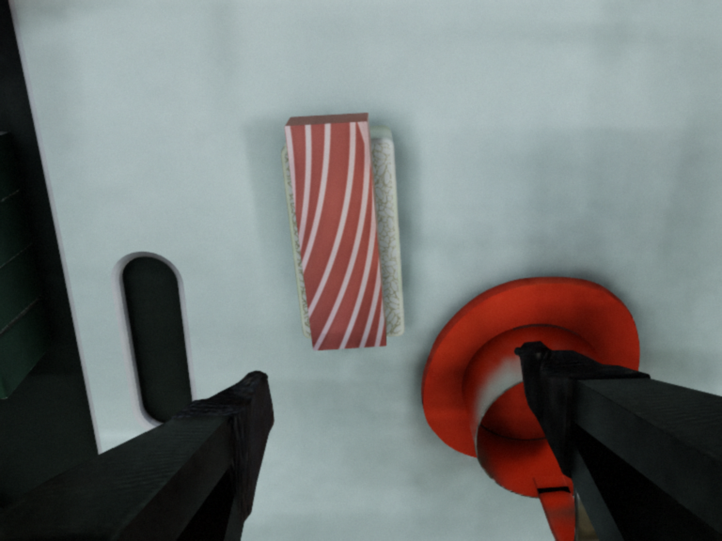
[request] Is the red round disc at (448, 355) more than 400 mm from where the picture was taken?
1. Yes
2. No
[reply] 2.
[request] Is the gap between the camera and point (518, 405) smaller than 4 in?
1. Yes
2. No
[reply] 2.
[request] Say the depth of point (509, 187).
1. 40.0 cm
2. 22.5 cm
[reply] 2.
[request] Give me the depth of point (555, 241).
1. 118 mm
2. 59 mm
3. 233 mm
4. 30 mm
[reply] 3.
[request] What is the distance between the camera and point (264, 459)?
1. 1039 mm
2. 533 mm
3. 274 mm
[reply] 3.
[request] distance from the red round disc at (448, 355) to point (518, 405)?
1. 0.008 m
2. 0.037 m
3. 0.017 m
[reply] 2.
